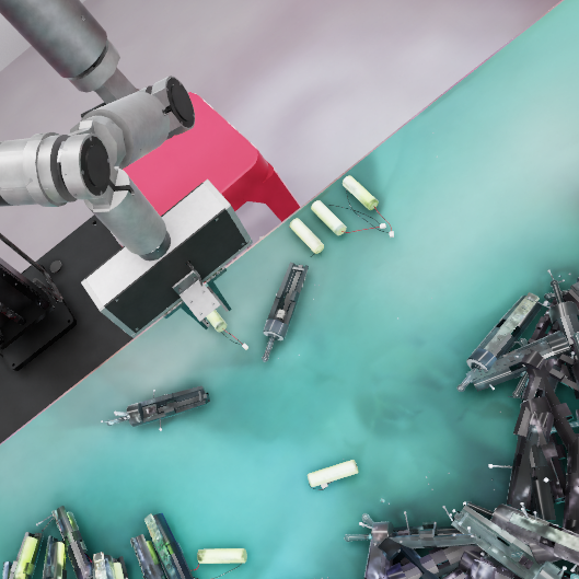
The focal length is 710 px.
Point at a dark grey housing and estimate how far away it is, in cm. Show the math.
Position in the image: (524, 315)
Edge pixels: (474, 371), (537, 296)
Size in pixels = √((537 - 474)² + (371 - 296)²) = 98 px
Physical size ≈ 10.3 cm
Depth = focal length × physical size / size in pixels = 710 × 10.3 / 98 = 74.6 cm
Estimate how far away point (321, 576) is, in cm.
71.9
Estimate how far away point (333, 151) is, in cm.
178.3
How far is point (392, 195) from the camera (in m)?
0.846
